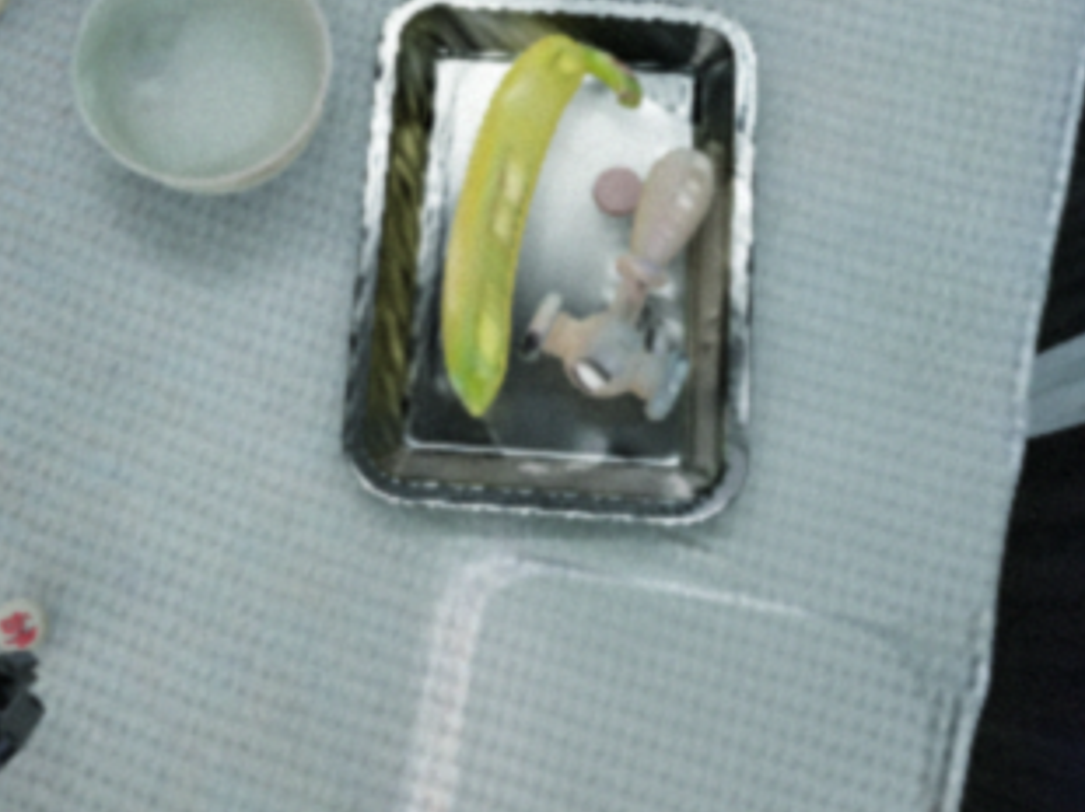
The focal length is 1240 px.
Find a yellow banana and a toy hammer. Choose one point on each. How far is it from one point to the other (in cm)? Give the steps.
Yellow banana: pixel (477, 355), depth ~ 57.3 cm
Toy hammer: pixel (666, 201), depth ~ 58.4 cm
Gap in the image plane ~ 11.5 cm
Depth gap = 58.4 - 57.3 = 1.1 cm
Distance = sqrt(gap in the image plane**2 + depth gap**2) = sqrt(11.5**2 + 1.1**2) = 11.6 cm
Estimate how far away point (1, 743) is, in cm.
42.4
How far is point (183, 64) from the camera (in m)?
0.629
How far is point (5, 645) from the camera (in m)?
0.571
